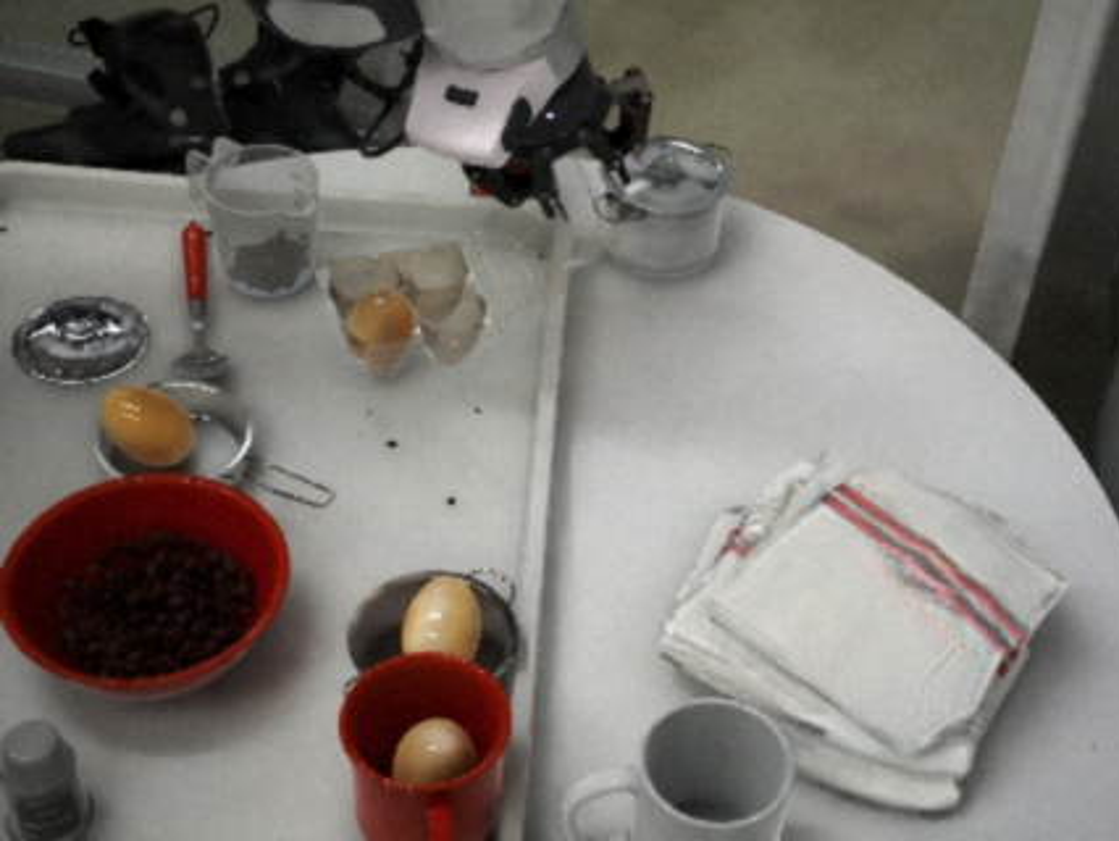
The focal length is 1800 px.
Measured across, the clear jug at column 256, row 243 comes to 7 centimetres.
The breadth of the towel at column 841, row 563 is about 16 centimetres.
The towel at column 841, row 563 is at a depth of 106 centimetres.
